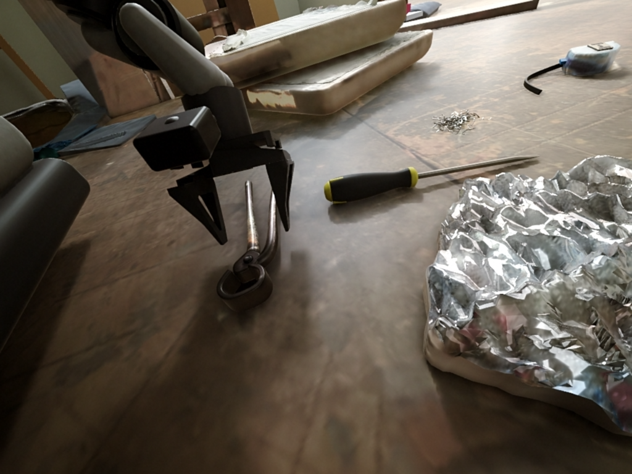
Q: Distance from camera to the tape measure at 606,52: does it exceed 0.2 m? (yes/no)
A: Yes
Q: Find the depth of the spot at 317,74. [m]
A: 0.551 m
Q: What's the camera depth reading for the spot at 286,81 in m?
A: 0.562 m
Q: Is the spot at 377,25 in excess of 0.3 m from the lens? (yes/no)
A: Yes
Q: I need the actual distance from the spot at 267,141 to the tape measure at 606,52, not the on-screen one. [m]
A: 0.593 m
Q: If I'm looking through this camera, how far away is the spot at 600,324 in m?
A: 0.139 m
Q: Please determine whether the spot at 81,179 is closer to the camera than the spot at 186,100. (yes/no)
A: No
